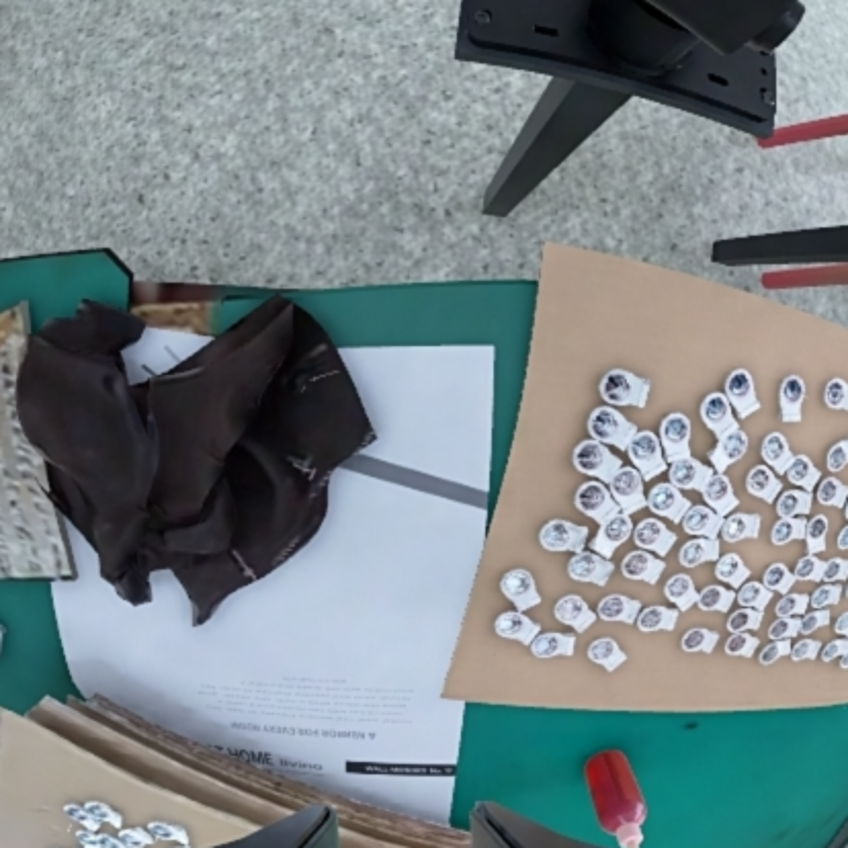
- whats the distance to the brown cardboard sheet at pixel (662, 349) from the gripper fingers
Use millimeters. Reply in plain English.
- 289 millimetres, roughly.
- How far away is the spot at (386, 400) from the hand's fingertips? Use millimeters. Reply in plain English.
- approx 247 millimetres
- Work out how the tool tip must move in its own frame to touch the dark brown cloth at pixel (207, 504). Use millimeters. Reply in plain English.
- The fingertips need to go 124 millimetres to the left, 65 millimetres up and 231 millimetres forward.
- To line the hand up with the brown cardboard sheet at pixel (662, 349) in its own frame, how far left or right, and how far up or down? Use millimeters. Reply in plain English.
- Aligning the claw with the brown cardboard sheet at pixel (662, 349) in the tool frame takes 150 millimetres to the right and 155 millimetres up.
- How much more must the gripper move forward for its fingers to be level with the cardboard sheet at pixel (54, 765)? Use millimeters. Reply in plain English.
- 211 millimetres in the pointing direction.
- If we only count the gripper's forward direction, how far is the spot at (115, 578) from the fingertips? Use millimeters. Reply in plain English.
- Close to 224 millimetres.
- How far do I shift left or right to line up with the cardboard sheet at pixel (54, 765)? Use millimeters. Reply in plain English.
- Roughly 251 millimetres to the left for the cardboard sheet at pixel (54, 765).
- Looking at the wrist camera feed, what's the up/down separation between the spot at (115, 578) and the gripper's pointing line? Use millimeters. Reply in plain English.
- Move 15 millimetres up.
